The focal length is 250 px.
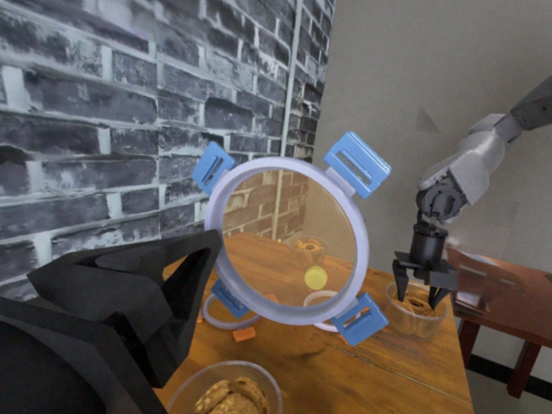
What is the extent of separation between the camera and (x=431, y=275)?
356 mm

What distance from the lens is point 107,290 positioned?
0.349 ft

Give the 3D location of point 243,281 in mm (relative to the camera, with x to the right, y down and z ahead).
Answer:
(-22, 58, 200)

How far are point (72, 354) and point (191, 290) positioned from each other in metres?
0.07

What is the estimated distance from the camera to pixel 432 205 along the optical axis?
397mm

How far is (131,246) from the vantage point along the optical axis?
0.502 feet

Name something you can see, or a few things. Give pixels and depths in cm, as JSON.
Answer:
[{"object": "clear biscuit container", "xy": [406, 320], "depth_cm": 42.4}, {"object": "ring biscuit", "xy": [203, 408], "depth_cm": 27.8}, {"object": "clear lid", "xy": [271, 242], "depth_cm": 17.7}]

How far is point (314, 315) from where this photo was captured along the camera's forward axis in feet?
0.55

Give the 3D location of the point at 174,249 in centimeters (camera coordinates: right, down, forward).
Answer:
(-5.1, 2.3, 14.4)

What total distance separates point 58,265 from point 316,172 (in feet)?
0.43

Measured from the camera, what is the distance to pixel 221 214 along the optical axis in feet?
0.63

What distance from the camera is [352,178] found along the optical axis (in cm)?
14.1

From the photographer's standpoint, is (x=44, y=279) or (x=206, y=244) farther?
(x=206, y=244)

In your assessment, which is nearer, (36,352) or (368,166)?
(36,352)

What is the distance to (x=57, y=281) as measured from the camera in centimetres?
12.4

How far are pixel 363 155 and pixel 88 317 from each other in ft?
0.44

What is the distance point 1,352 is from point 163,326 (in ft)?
0.16

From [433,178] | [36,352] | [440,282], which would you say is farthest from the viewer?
[433,178]
